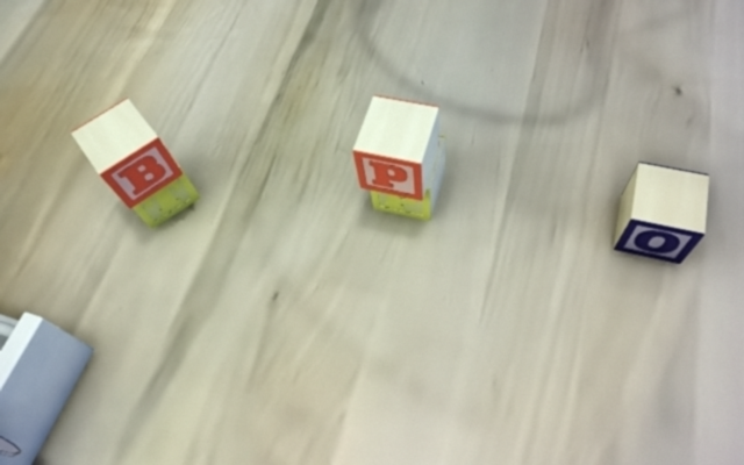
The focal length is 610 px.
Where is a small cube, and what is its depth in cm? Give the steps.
Position in the image: (659, 200)
Edge pixels: (655, 259), (671, 167)
Span in the image = √((671 − 655)² + (259 − 167)²) = 93 px
Physical span ≈ 4.1 cm
Depth = focal length × physical span ÷ span in the image = 610 × 4.1 ÷ 93 = 26.9 cm
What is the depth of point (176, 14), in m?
0.381
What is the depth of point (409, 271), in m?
0.285
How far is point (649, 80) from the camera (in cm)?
32.2
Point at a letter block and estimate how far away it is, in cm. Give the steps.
Position in the image: (390, 128)
Edge pixels: (386, 193), (406, 100)
Span in the image = √((406 − 386)² + (193 − 100)²) = 95 px
Physical span ≈ 4.1 cm
Depth = focal length × physical span ÷ span in the image = 610 × 4.1 ÷ 95 = 26.3 cm
